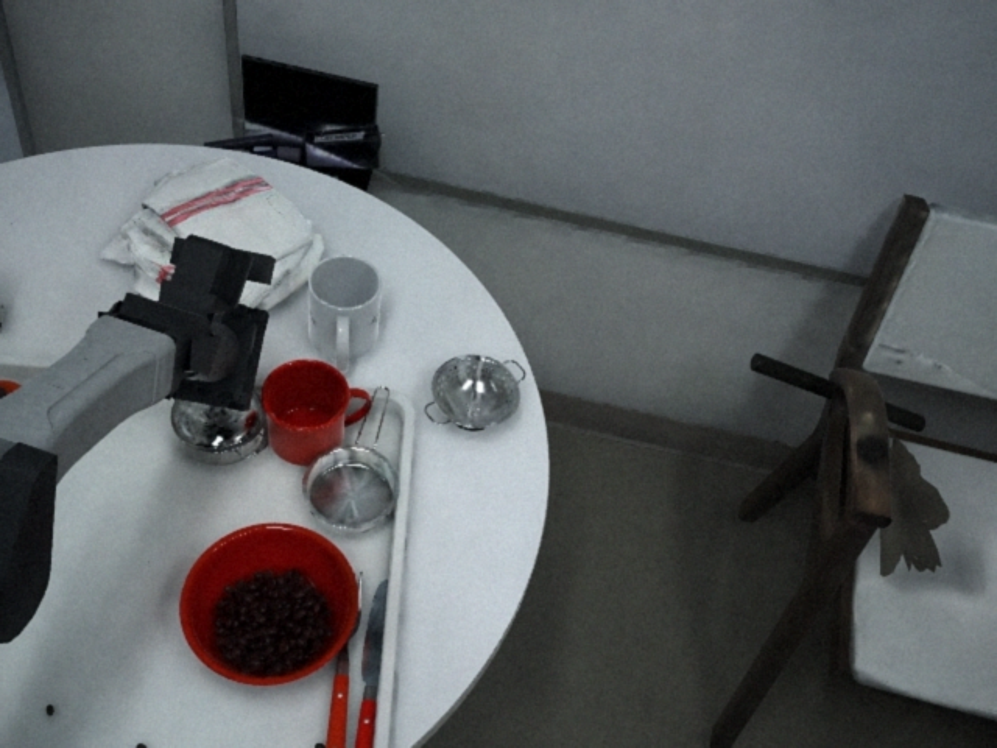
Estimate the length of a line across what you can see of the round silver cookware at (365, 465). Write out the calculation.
True span ≈ 8.4 cm
Edge pixels: (342, 445), (398, 495)
Span in the image = √((398 - 342)² + (495 - 445)²) = 75 px
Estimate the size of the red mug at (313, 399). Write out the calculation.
True span ≈ 11.1 cm
Edge pixels: (272, 448), (338, 370)
Span in the image = √((338 - 272)² + (448 - 370)²) = 102 px
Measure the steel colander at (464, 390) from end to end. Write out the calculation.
True span ≈ 10.0 cm
Edge pixels: (431, 384), (520, 401)
Span in the image = √((520 - 431)² + (401 - 384)²) = 91 px
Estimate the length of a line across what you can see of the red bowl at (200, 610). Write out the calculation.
True span ≈ 16.2 cm
Edge pixels: (179, 603), (357, 603)
Span in the image = 357 - 179 = 178 px
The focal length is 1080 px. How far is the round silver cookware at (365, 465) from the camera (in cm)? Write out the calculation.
Depth = focal length · true span / span in the image = 1080 · 8.4 / 75 = 121.0 cm
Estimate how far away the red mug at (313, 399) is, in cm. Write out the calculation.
Depth = focal length · true span / span in the image = 1080 · 11.1 / 102 = 117.5 cm
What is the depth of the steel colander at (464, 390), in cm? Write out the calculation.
Depth = focal length · true span / span in the image = 1080 · 10.0 / 91 = 118.7 cm
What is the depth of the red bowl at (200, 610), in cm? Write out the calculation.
Depth = focal length · true span / span in the image = 1080 · 16.2 / 178 = 98.3 cm
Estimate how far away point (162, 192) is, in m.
1.28
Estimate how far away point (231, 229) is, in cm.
124.5
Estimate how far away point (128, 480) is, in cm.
112.0
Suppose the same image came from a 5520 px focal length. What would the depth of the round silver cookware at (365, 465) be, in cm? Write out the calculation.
Depth = focal length · true span / span in the image = 5520 · 8.4 / 75 = 618.2 cm
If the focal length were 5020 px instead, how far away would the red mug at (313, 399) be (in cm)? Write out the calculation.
Depth = focal length · true span / span in the image = 5020 · 11.1 / 102 = 546.3 cm
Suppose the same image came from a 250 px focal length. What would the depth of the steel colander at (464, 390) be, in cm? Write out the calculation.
Depth = focal length · true span / span in the image = 250 · 10.0 / 91 = 27.5 cm
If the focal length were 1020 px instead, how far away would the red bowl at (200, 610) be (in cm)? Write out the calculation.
Depth = focal length · true span / span in the image = 1020 · 16.2 / 178 = 92.8 cm
